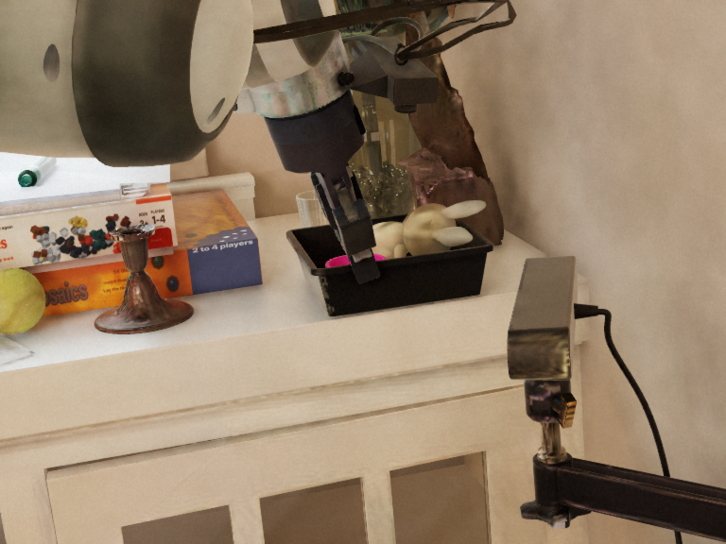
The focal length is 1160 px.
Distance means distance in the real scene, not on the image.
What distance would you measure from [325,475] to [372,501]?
58 millimetres

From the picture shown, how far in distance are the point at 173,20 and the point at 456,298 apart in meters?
0.706

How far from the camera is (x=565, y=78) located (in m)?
1.097

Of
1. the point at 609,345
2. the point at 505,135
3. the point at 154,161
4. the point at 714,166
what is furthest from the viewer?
the point at 505,135

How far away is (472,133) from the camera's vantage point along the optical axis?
4.154 feet

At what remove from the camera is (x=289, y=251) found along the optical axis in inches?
51.87

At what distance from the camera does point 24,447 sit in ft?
3.452

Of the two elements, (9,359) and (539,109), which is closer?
(9,359)

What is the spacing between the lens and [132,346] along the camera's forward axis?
1.041 meters

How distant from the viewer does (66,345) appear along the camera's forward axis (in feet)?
3.478

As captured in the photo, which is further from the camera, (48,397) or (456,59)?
(456,59)

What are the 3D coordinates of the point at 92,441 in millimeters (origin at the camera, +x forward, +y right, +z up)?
(1066, -248, -155)

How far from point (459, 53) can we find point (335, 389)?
0.490 meters

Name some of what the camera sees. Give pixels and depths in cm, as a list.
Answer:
- candle holder [135,317]: 108.8 cm

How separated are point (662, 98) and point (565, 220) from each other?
9.93 inches

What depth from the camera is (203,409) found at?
42.67 inches

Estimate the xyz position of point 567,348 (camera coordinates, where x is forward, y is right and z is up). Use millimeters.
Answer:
(606, 107, -40)

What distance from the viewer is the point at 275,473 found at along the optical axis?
1.101m
